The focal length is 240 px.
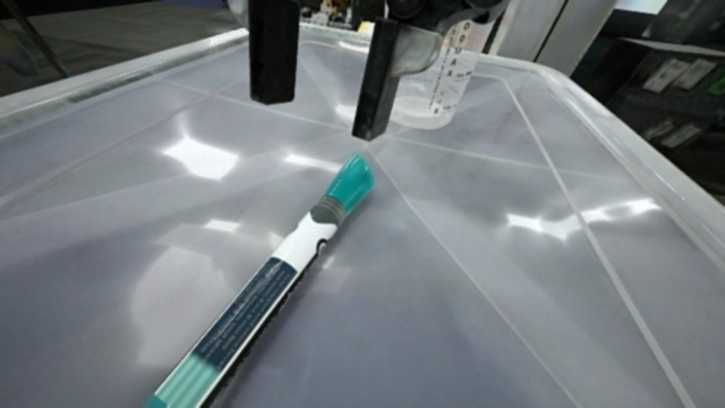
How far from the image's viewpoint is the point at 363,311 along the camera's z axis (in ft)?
0.317

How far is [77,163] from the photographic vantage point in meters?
0.128

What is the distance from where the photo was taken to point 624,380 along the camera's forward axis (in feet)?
0.276

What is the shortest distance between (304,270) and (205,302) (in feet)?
0.131

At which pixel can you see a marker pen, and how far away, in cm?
[290,265], 9.0 cm

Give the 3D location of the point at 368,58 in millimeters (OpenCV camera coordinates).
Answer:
(2, -47, 78)

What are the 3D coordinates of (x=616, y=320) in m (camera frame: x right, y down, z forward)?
(0.105, 0.048, 0.100)

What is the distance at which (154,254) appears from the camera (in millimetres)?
103

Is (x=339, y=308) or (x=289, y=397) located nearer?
(x=289, y=397)

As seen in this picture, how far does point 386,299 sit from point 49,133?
21.5cm

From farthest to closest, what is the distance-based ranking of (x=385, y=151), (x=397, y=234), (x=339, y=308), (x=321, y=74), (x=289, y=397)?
(x=321, y=74), (x=385, y=151), (x=397, y=234), (x=339, y=308), (x=289, y=397)

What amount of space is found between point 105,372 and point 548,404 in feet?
0.461

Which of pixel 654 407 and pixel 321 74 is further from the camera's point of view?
pixel 321 74

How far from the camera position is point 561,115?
246 millimetres

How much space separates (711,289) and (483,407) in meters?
0.130

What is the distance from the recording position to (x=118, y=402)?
7.0 cm

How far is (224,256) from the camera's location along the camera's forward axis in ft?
0.353

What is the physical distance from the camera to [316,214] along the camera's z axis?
10.7cm
